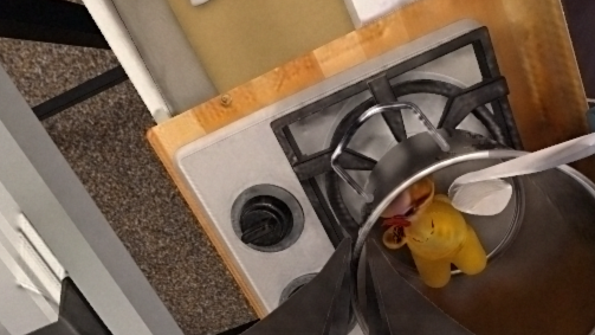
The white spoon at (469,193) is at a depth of 14.4 centimetres.
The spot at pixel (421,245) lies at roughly 13.4 centimetres from the camera.
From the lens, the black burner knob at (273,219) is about 20.4 centimetres away.
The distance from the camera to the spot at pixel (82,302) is 22.9 centimetres.
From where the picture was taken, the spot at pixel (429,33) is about 17.3 centimetres away.
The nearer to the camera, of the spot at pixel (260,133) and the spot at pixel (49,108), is the spot at pixel (260,133).
